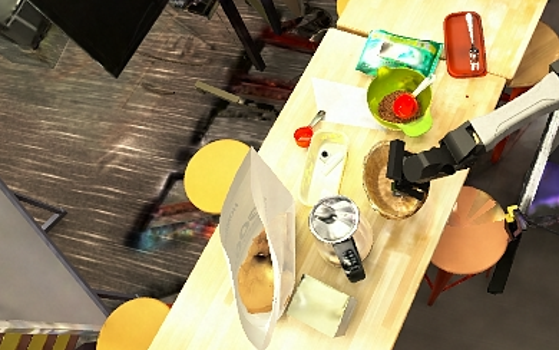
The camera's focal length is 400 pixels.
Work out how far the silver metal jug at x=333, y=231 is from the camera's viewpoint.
880 millimeters.

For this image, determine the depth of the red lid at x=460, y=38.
1228 millimeters.

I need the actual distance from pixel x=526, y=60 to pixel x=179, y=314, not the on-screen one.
1508 millimeters.

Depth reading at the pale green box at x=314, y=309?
898 millimeters.

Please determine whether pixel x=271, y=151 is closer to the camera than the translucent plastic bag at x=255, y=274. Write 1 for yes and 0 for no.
0

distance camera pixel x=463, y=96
1153 millimeters.

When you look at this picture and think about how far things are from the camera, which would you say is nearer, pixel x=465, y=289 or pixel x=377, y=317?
Pixel x=377, y=317.

